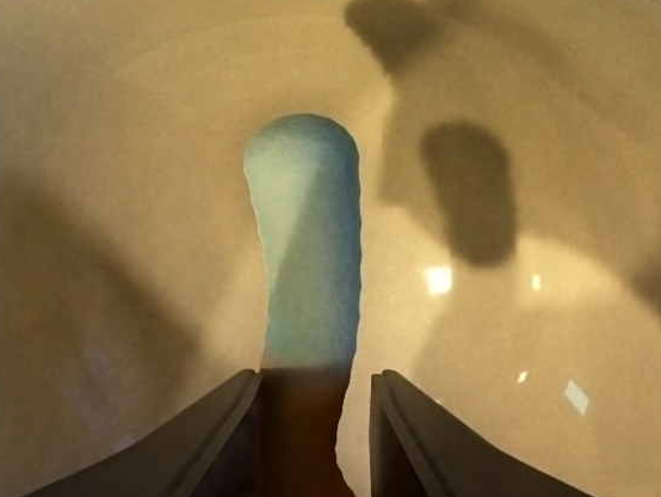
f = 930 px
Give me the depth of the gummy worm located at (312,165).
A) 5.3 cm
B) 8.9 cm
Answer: B
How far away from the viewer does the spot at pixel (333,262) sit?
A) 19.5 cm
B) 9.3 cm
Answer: B
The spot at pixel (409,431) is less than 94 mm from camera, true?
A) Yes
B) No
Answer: A
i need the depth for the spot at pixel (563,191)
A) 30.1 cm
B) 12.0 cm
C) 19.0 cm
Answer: B
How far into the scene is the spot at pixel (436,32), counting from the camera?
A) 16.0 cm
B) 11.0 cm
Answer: B
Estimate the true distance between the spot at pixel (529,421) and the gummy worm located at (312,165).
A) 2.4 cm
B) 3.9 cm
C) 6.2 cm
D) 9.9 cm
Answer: C
